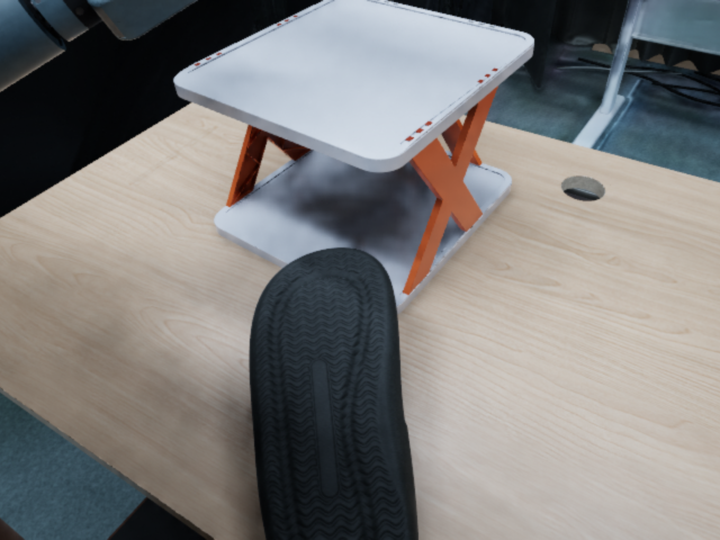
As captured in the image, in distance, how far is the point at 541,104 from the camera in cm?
198.8

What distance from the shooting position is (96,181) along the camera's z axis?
2.347 feet

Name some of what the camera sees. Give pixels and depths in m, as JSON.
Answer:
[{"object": "black flip flop", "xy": [345, 438], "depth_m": 0.393}]

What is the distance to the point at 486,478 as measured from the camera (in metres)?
0.42

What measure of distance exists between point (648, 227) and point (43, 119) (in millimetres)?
1626

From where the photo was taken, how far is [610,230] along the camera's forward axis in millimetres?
607

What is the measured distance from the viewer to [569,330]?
513mm

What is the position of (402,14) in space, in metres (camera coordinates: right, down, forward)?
(0.045, -0.270, 0.609)

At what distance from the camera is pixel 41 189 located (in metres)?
1.72

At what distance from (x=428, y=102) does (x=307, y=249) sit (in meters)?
0.20

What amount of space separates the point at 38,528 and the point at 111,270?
67.9 centimetres

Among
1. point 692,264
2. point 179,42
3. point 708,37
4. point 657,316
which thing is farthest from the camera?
point 179,42

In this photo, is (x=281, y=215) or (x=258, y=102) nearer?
(x=258, y=102)

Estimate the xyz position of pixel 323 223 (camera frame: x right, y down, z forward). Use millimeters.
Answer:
(-39, -50, 618)

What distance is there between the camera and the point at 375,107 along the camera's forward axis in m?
0.47

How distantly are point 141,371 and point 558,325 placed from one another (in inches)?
14.55

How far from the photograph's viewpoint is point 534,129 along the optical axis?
6.132 feet

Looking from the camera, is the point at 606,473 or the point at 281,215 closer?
the point at 606,473
